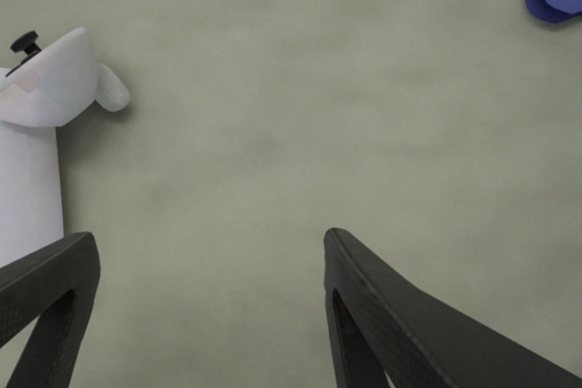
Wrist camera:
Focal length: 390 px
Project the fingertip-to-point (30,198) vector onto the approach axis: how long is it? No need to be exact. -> 0.06 metres
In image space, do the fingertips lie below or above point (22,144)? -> below
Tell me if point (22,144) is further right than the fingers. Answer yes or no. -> no
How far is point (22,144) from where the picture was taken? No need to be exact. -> 0.17 metres
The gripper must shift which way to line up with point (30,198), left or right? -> left
